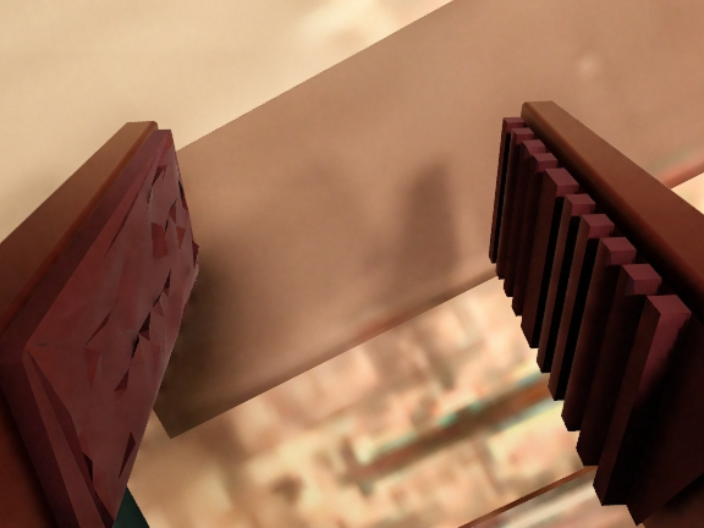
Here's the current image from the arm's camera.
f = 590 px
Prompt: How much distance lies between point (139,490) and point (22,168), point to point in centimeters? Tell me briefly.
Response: The Euclidean distance from point (139,490) to point (22,168) measures 6.6 cm.

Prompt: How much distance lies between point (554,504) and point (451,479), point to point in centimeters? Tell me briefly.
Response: The Euclidean distance from point (554,504) to point (451,479) measures 2.0 cm.

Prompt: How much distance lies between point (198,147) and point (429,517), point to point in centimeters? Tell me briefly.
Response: The Euclidean distance from point (198,147) to point (429,517) measures 8.3 cm.

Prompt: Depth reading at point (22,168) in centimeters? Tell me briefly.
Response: The camera sees point (22,168) at a depth of 10.6 cm.

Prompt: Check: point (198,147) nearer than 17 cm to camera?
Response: yes

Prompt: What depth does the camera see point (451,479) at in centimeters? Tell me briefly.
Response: The distance between the lens and point (451,479) is 11.4 cm.

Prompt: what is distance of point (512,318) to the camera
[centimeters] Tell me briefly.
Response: The camera sees point (512,318) at a depth of 11.1 cm.

